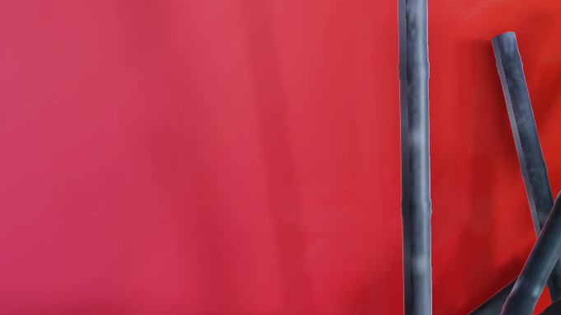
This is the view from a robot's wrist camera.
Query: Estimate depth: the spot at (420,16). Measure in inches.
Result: Approx. 7.9 inches
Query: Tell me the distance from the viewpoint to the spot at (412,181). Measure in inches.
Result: Approx. 8.1 inches
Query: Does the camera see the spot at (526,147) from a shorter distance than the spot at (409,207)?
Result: No
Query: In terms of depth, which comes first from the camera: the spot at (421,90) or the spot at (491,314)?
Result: The spot at (421,90)
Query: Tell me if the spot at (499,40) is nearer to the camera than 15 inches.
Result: Yes
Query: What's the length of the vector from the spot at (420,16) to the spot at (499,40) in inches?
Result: Approx. 3.2 inches
